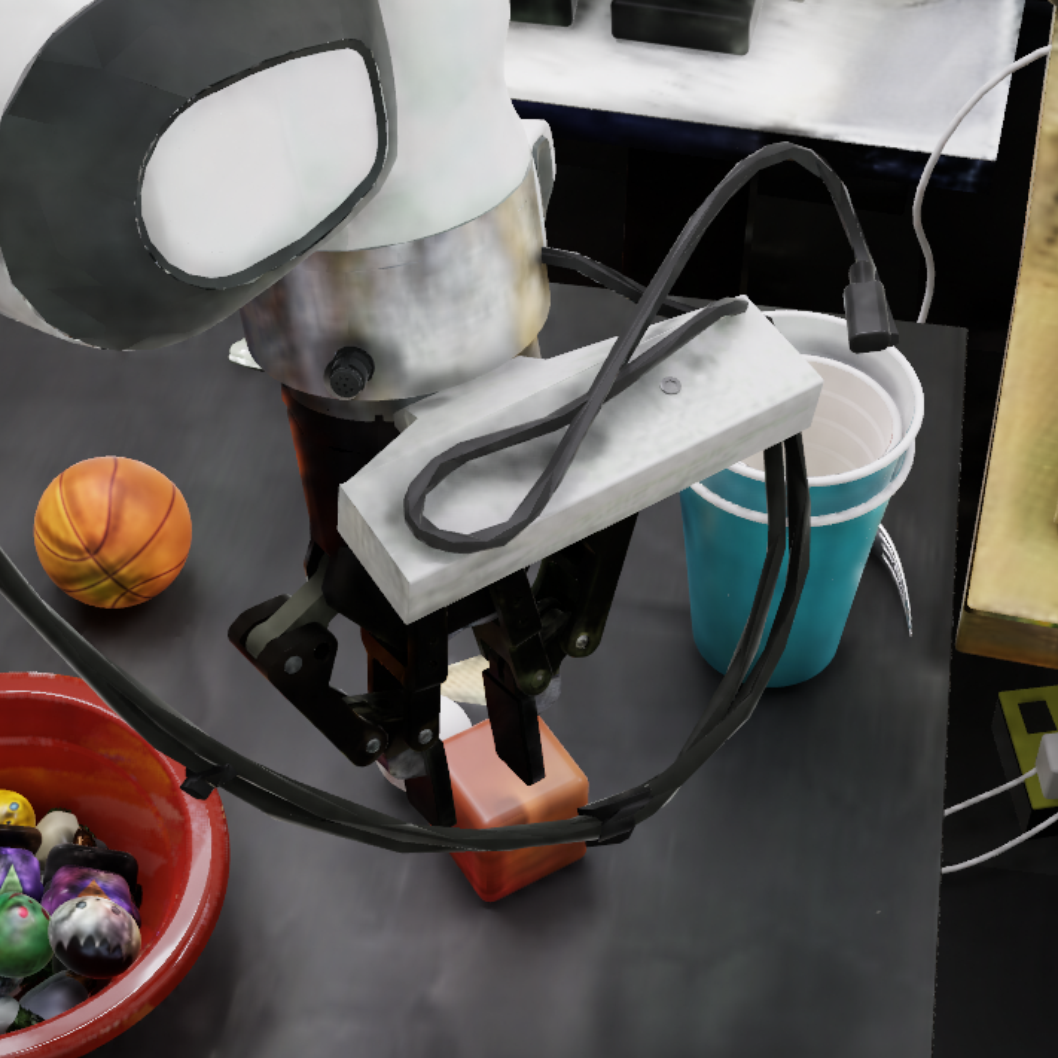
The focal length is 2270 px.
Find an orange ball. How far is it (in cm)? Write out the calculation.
Position in the image: (133, 557)
Opposite edges: (34, 532), (191, 532)
Apparent size = 191 - 34 = 157 px
True size ~ 6.4 cm
Distance from the camera = focal length * true size / apparent size = 2270 * 6.4 / 157 = 92.5 cm
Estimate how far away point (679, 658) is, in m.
0.948
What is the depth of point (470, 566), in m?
0.570
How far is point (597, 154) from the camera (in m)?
2.351
